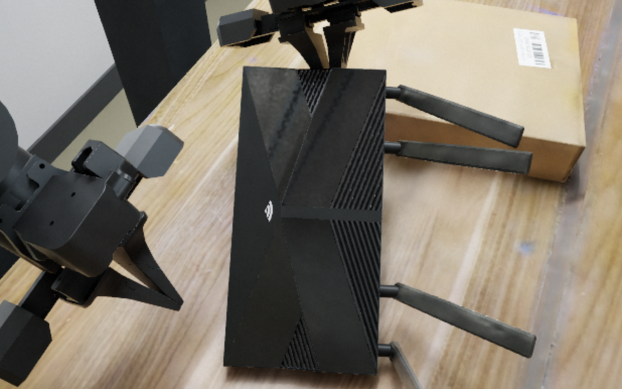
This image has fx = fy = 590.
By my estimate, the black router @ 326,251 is 495 millimeters from the camera.
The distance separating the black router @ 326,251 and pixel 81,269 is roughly 220 millimeters.
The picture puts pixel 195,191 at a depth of 619 millimeters.
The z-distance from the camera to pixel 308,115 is 513 millimeters.
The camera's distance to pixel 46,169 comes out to 356 millimeters.
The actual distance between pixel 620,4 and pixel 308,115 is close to 564 millimeters.
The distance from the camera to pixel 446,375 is 503 millimeters.
